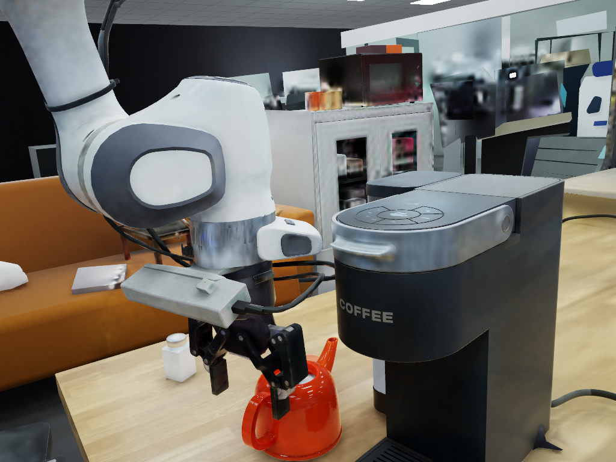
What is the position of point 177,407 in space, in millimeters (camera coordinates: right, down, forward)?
(-183, 248, 738)

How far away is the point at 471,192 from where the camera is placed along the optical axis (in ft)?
1.744

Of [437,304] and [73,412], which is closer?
[437,304]

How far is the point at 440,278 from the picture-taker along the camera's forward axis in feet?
1.363

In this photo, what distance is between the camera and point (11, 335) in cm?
189.8

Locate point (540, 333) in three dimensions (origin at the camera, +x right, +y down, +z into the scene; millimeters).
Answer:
(254, 112, 574)

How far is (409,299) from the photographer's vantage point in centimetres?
41.5

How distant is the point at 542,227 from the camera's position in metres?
0.538

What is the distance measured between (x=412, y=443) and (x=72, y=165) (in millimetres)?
450

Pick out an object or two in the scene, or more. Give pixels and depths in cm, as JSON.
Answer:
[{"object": "white container", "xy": [184, 363], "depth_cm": 80.3}, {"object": "black coffee machine", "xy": [462, 292], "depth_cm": 43.3}, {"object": "power cord", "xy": [568, 396], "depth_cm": 66.4}, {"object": "flat silver slab", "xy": [86, 277], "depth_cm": 223.3}]

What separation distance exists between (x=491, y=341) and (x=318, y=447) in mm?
253

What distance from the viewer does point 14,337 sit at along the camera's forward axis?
1905 mm

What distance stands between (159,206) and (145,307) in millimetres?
1841

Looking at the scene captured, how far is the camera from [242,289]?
0.444 m

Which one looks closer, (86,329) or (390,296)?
(390,296)

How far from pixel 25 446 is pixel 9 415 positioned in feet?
5.594

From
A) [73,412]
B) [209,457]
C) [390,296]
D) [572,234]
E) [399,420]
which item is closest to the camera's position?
[390,296]

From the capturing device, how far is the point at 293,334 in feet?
1.704
